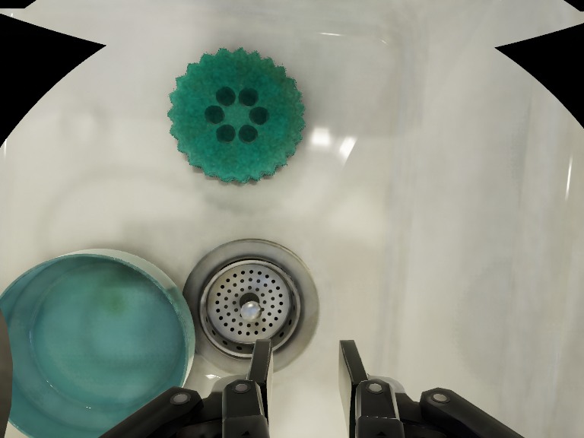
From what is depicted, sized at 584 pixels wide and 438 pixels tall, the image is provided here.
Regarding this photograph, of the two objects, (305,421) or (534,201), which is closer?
(534,201)

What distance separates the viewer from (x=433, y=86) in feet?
1.041

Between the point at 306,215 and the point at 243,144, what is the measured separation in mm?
82

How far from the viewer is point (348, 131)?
354 millimetres

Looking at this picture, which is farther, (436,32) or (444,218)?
(436,32)

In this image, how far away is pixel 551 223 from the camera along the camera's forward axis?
193 mm

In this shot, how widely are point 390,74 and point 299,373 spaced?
0.258 m

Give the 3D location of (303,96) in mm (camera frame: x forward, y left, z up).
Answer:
(351, -9, 99)

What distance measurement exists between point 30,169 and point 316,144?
0.753 ft

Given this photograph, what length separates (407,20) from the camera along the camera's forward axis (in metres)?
0.337

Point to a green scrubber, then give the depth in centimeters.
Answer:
[236,94], 31.1 centimeters

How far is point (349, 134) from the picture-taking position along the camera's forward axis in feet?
1.162

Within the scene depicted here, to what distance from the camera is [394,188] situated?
35.2 centimetres

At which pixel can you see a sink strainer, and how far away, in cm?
(239, 295), 37.3 cm

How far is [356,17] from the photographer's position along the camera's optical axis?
34.2 cm

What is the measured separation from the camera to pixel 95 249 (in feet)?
1.081

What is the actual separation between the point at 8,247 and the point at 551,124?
0.380m

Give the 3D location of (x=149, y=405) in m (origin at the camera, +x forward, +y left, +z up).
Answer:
(0.128, 0.042, -0.055)

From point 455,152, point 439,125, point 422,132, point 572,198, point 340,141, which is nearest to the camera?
point 572,198
